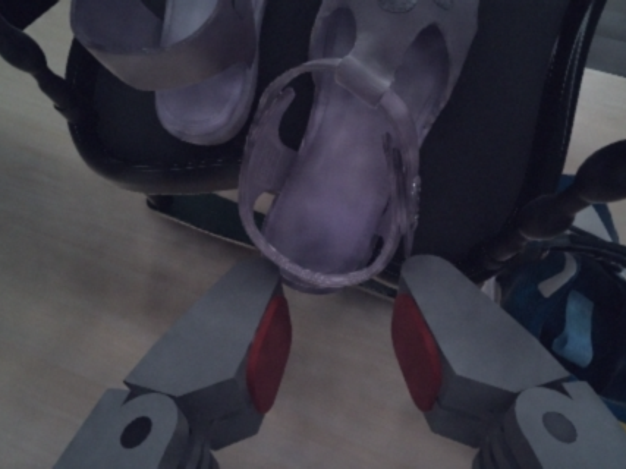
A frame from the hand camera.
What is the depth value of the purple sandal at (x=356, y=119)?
That's 0.135 meters.
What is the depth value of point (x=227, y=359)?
That's 0.077 meters.
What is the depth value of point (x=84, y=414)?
That's 0.218 meters.
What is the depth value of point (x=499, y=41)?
That's 0.143 meters.
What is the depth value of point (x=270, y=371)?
That's 0.091 meters.
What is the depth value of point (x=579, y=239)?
That's 0.156 meters.
